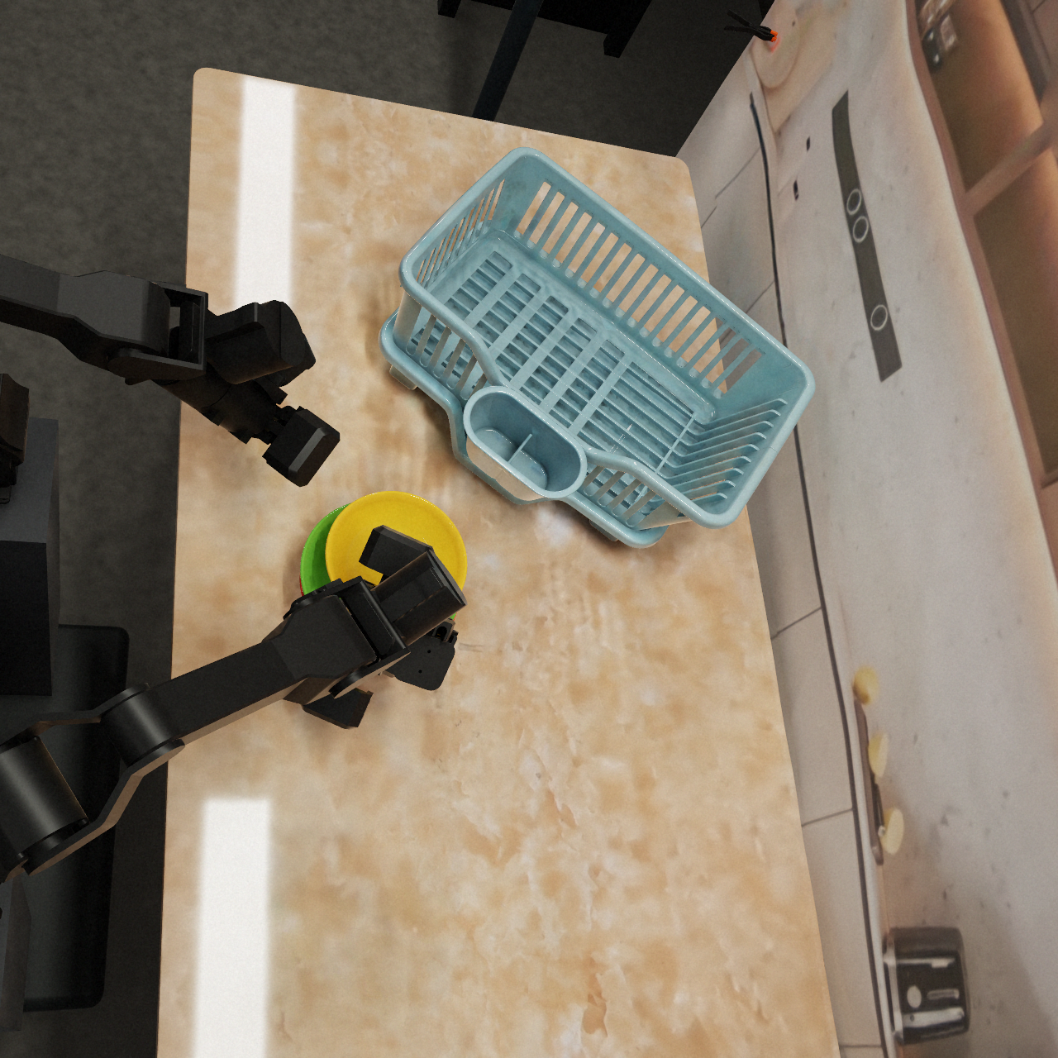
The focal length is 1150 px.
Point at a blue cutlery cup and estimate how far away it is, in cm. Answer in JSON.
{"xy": [509, 467], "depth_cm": 120.6}
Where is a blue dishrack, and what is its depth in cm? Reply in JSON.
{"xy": [597, 361], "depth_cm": 141.8}
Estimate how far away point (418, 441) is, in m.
1.345
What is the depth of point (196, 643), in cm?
116.3
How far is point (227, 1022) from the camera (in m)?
1.040
